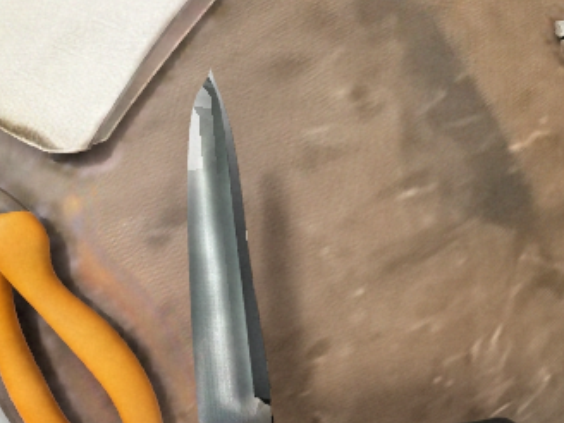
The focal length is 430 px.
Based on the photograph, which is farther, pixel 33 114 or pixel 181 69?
pixel 181 69

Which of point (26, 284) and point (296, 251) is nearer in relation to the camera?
point (26, 284)

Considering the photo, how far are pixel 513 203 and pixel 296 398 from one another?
0.146 metres

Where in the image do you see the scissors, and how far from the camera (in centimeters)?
[236, 318], 12.3 centimeters

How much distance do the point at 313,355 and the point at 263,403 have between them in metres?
0.068

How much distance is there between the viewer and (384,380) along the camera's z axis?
0.189 meters

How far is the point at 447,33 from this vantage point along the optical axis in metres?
0.203

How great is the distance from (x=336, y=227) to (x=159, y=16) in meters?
0.120

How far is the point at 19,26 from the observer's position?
0.509ft

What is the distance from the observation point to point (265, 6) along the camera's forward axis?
0.625 feet

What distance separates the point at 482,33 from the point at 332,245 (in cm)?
14.4

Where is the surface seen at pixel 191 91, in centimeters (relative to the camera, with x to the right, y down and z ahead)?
(-3.9, -5.3, 18.3)

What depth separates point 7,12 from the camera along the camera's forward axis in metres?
0.154

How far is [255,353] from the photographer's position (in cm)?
12.6

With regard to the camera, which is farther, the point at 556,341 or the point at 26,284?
the point at 556,341

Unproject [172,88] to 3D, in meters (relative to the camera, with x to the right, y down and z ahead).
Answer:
(-0.047, -0.055, 0.182)

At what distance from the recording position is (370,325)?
18.9 centimetres

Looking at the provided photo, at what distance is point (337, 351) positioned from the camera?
18.6 cm
